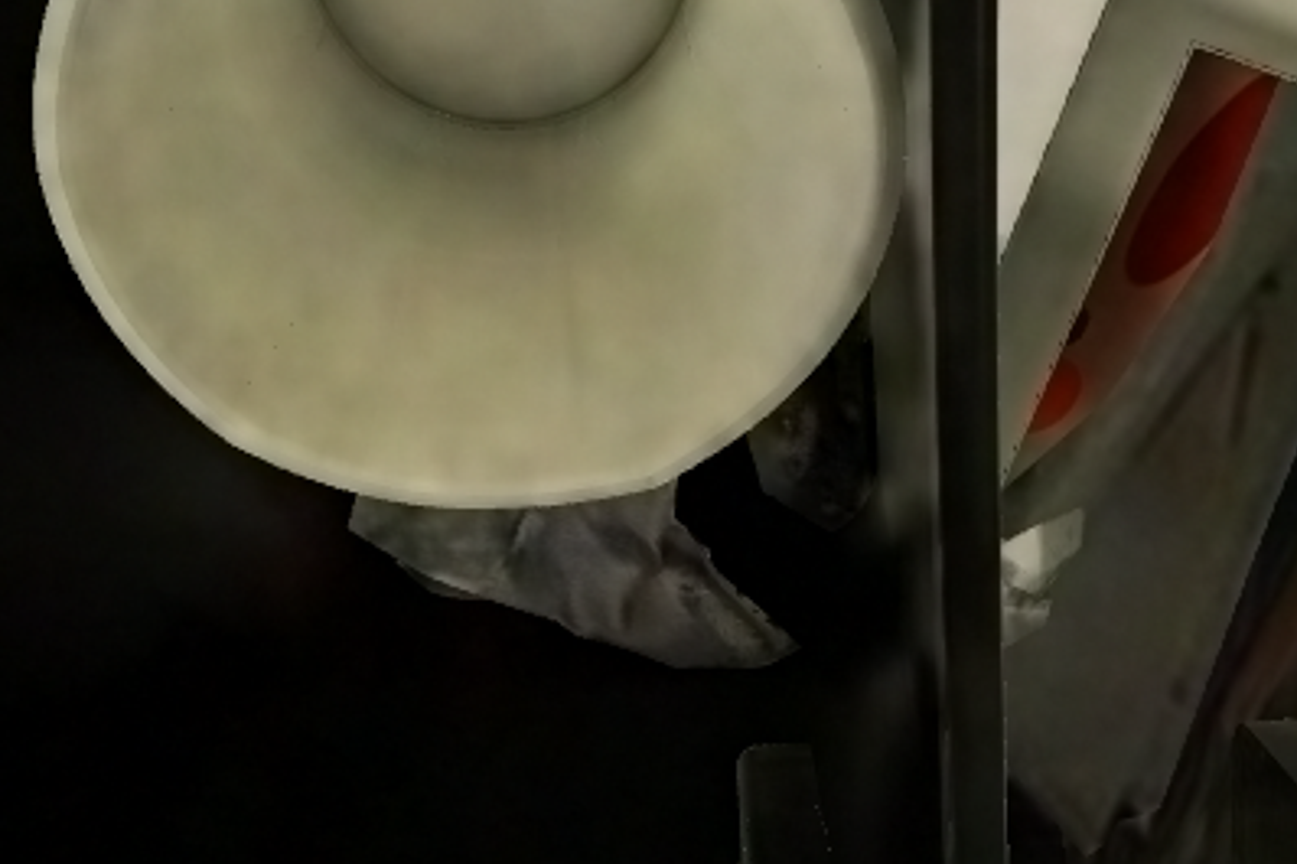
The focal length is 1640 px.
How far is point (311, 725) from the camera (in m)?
0.281
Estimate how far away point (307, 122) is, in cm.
23.8
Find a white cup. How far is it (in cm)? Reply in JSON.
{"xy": [558, 86], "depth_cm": 26.8}
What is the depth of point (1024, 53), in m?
0.306
